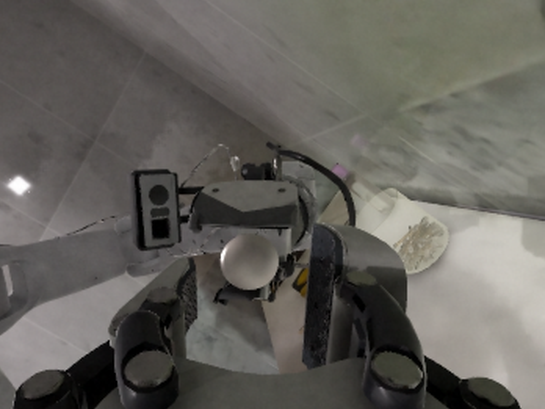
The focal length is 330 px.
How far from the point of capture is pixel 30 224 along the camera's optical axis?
769 mm

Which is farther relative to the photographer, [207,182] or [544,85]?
[207,182]

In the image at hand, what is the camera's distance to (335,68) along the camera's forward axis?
1.007 feet

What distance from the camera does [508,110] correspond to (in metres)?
0.229

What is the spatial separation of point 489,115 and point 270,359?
815 millimetres

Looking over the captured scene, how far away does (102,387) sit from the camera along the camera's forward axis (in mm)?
75

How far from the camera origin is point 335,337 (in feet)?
0.302

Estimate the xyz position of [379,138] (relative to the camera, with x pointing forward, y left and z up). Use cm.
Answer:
(40.5, -11.8, 7.3)

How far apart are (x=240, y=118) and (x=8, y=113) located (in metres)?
0.551

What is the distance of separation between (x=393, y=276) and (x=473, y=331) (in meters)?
0.262

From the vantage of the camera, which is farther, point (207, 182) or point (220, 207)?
point (207, 182)

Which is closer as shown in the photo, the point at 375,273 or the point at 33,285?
the point at 375,273

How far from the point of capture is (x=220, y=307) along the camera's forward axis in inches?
33.58

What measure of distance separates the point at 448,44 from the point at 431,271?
26.3 cm

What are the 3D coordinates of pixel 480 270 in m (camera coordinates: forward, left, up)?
(0.341, -0.194, -0.064)

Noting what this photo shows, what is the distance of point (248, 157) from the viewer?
822 millimetres

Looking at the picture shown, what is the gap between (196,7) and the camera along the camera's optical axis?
35.9cm
